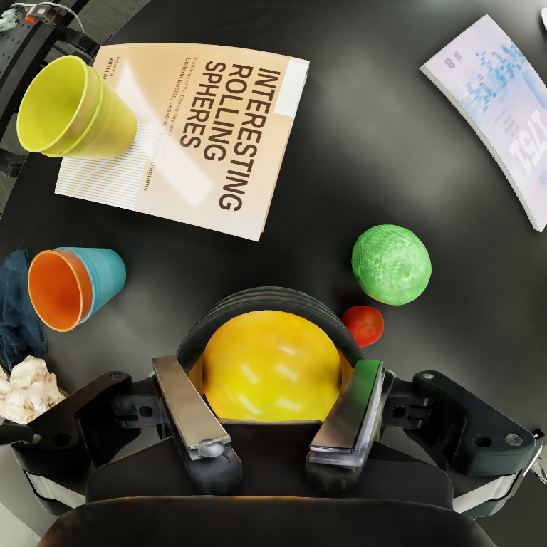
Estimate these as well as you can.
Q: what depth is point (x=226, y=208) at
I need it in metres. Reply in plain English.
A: Estimated at 0.245 m.
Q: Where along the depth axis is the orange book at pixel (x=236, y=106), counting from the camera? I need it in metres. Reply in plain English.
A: It's about 0.227 m away.
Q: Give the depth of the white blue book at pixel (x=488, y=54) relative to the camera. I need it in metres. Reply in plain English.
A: About 0.218 m from the camera.
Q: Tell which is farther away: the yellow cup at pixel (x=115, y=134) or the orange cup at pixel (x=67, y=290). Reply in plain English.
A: The orange cup is more distant.
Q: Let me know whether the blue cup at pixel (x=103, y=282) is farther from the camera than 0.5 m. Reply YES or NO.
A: NO.
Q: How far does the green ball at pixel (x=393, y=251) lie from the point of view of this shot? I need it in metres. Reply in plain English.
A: About 0.223 m from the camera.
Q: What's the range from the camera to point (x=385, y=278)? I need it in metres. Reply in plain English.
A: Maybe 0.225 m.
